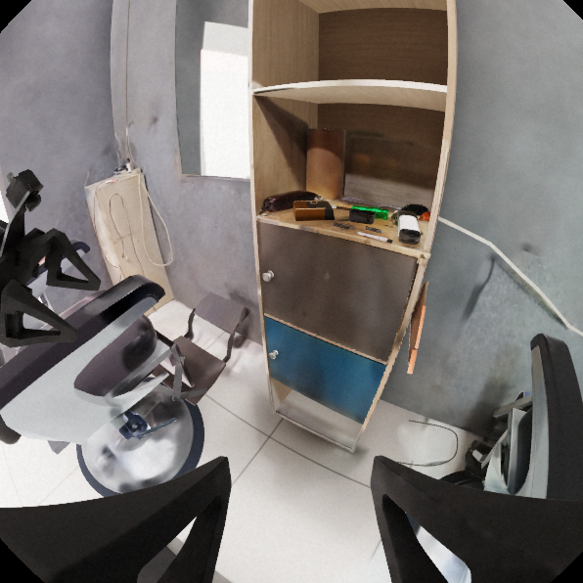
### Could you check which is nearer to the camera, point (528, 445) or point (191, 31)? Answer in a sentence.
It looks like point (528, 445) is nearer.

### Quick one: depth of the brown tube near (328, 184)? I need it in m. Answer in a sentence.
That's 0.675 m.

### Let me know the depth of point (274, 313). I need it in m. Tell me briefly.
Estimated at 0.751 m.

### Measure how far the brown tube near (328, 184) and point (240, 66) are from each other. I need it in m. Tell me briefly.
approx 0.523 m

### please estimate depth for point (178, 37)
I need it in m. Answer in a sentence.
That's 0.685 m.

